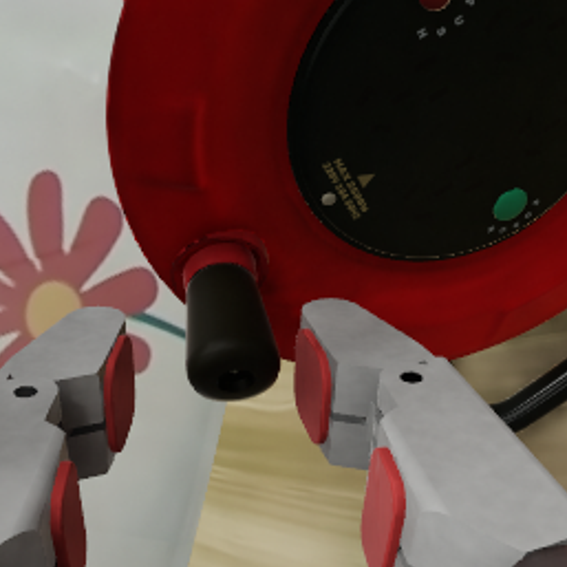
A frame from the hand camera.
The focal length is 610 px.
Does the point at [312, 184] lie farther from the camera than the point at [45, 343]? Yes.
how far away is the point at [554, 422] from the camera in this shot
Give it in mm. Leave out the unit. 306
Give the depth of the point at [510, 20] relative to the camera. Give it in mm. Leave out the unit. 170
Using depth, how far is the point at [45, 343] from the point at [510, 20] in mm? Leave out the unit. 170
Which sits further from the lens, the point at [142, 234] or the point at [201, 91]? point at [142, 234]
